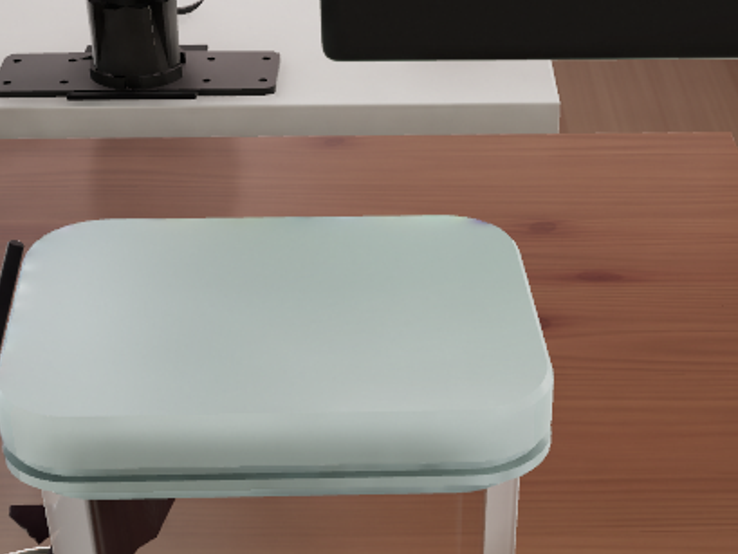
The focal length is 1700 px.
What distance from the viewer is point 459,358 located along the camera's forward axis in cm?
41.4

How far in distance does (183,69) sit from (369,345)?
84.8cm

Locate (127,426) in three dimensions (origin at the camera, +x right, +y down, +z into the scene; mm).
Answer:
(-56, 35, 396)

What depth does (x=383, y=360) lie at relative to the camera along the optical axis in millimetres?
414

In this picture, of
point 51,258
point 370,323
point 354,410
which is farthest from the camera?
point 51,258

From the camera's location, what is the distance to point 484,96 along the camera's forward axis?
120.4cm

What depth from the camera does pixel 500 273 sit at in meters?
0.45

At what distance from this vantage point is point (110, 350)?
16.57 inches

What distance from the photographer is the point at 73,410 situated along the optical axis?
39.8 cm

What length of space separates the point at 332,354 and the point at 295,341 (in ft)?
0.04

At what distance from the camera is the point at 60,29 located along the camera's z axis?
132.8 cm

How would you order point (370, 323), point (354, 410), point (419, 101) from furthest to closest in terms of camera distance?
point (419, 101) > point (370, 323) > point (354, 410)

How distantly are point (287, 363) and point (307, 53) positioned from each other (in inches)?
34.89

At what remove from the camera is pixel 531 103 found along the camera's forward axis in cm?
119.4

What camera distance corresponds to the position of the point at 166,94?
1206mm

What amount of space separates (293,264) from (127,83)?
0.78m

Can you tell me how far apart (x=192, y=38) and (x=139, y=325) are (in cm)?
90.1

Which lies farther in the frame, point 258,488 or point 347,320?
point 347,320

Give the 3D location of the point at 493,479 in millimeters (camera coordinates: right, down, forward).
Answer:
(30, 48, 403)

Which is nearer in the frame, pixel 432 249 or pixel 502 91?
pixel 432 249

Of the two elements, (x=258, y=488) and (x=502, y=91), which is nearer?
(x=258, y=488)

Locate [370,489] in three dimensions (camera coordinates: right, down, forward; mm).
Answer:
(0, 51, 409)

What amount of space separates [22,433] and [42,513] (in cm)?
17.6
